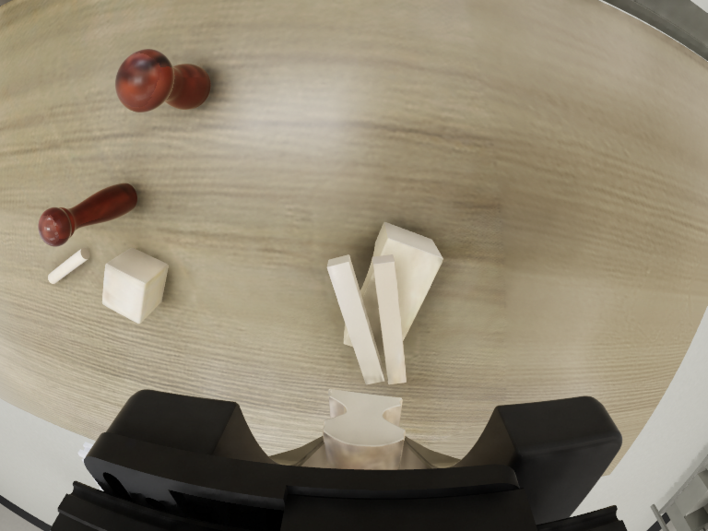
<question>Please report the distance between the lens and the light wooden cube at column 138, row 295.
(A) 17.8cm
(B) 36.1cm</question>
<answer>A</answer>
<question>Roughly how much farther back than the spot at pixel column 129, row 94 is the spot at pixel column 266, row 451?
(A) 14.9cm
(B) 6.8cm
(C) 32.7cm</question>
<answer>A</answer>
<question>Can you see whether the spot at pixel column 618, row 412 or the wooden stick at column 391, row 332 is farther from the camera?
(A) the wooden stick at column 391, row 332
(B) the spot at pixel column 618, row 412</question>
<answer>B</answer>
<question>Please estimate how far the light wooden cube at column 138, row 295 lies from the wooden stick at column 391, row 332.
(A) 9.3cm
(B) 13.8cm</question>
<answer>B</answer>
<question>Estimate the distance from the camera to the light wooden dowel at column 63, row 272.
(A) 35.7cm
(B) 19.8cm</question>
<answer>B</answer>
